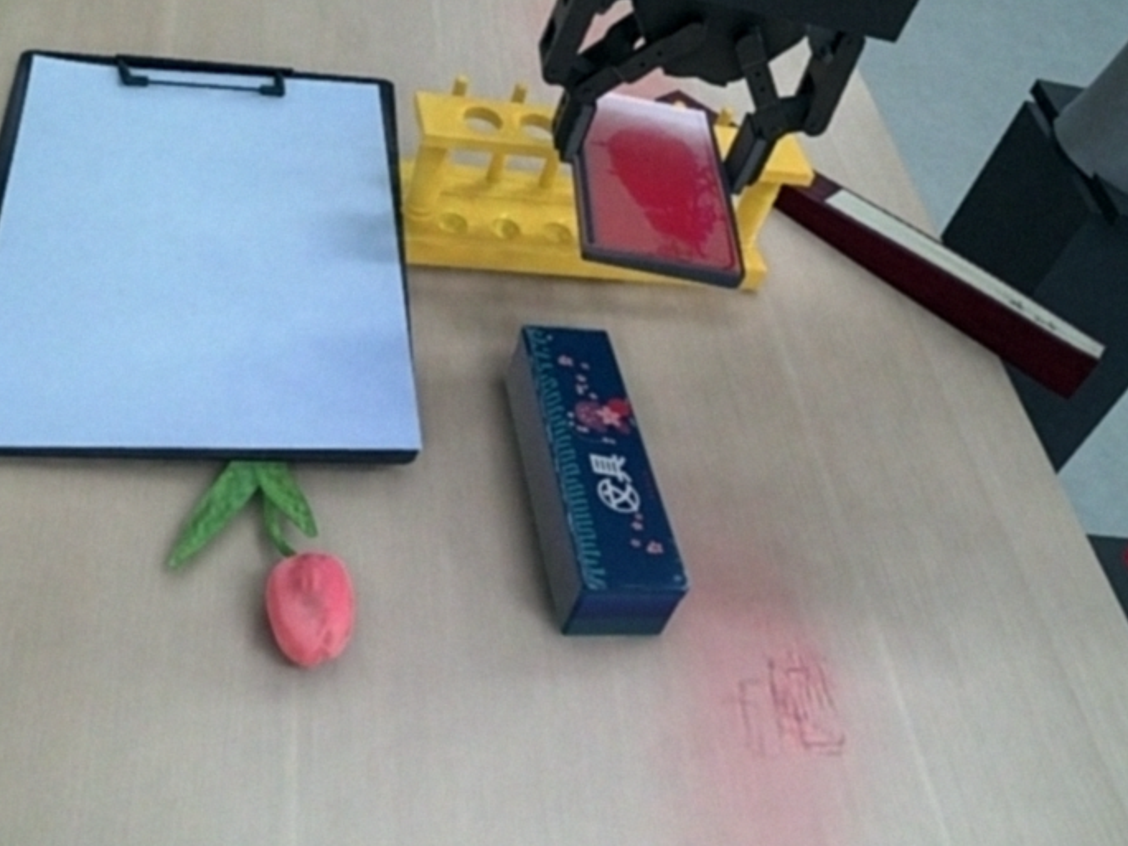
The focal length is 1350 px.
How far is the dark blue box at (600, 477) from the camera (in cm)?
65.9
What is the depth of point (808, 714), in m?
0.608
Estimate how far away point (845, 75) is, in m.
0.629
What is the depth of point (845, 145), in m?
0.963
